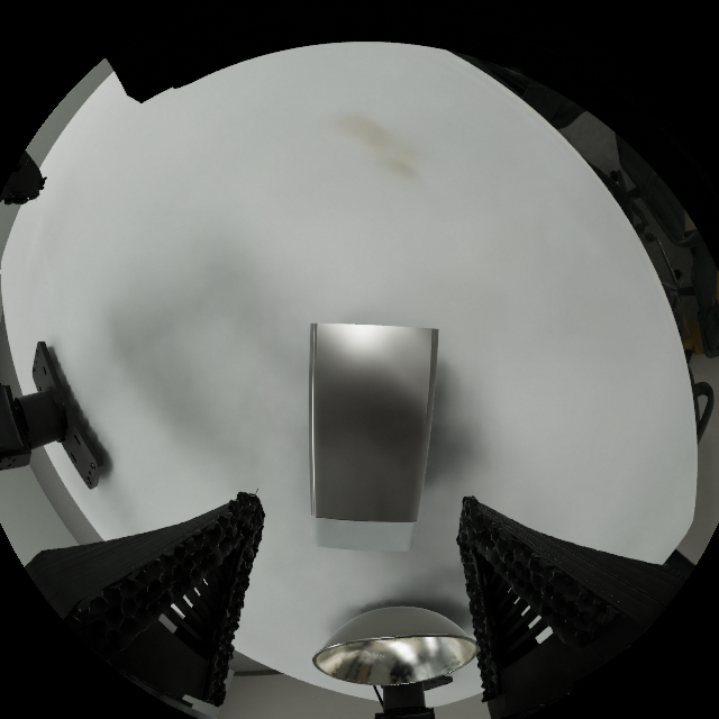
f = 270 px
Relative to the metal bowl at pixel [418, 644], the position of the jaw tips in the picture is higher.
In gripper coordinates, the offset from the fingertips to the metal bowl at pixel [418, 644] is 3 inches to the right, 12 inches down and 2 inches forward.
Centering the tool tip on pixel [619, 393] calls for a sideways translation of 10 inches to the right.
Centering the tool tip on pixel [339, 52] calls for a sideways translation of 1 inch to the left.
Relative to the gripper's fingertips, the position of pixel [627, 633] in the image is lower.
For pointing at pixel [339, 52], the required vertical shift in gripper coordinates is up.
